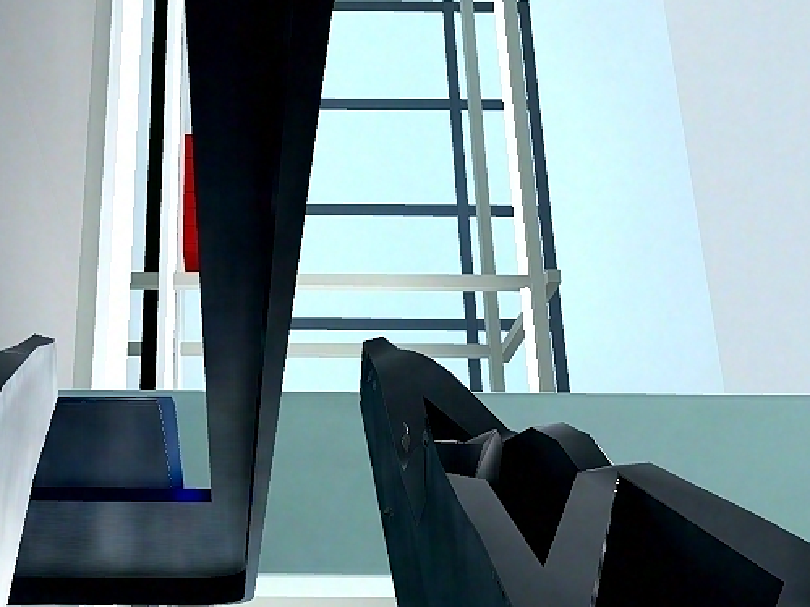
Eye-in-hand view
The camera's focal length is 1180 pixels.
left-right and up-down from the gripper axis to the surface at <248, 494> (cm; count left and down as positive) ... [0, 3]
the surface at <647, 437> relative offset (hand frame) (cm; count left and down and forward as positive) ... [-12, 15, 21]
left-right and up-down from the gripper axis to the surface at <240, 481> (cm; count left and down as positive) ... [0, 3]
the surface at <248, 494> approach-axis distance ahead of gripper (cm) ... 3
